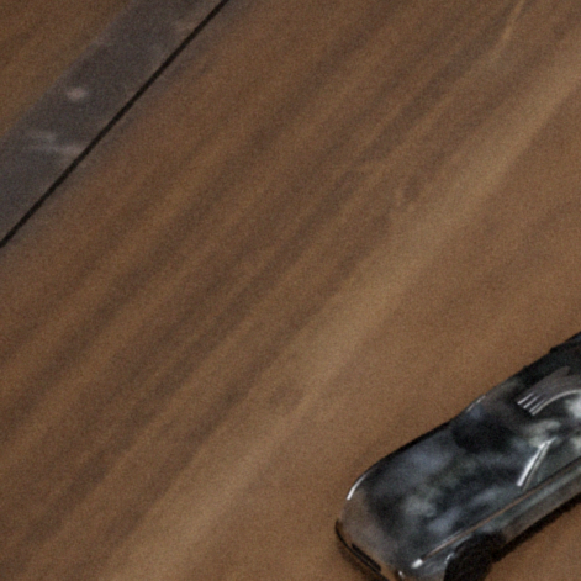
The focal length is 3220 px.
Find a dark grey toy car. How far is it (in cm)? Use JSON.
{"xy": [529, 471], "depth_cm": 56.7}
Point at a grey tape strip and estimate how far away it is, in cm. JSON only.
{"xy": [61, 119], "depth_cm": 66.8}
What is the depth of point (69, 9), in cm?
70.1
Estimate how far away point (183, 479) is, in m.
0.589
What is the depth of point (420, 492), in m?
0.567
